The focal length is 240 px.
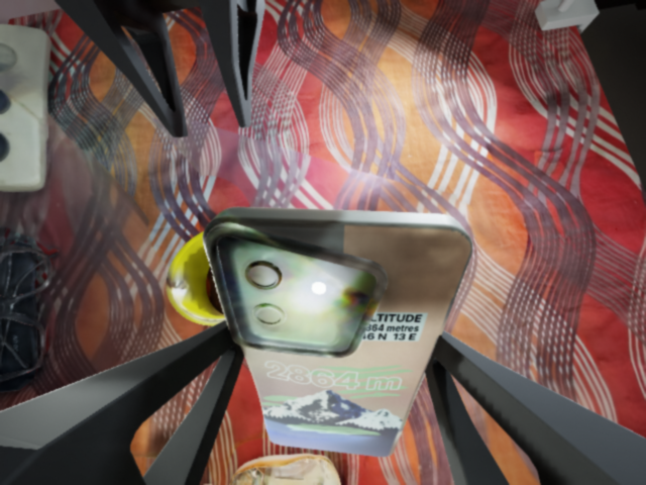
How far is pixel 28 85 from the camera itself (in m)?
0.308

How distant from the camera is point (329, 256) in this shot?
0.070m

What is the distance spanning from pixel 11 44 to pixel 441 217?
555 mm

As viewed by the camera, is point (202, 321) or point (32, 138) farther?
point (32, 138)

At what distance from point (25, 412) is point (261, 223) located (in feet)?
0.188

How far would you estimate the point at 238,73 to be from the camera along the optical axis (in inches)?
5.34

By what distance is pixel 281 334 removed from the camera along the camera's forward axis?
0.092m

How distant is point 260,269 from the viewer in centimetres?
7.4

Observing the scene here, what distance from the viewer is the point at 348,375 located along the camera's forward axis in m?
0.105

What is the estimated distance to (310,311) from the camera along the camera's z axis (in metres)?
0.083

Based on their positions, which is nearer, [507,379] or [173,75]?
[507,379]

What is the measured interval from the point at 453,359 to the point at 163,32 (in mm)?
239

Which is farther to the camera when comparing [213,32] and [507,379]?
[213,32]

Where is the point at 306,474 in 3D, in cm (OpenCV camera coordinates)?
(-1.4, 20.2, 21.1)

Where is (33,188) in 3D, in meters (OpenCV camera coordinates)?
(-0.347, -0.065, 0.290)

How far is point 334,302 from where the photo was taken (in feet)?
0.263

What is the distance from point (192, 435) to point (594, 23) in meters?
1.958
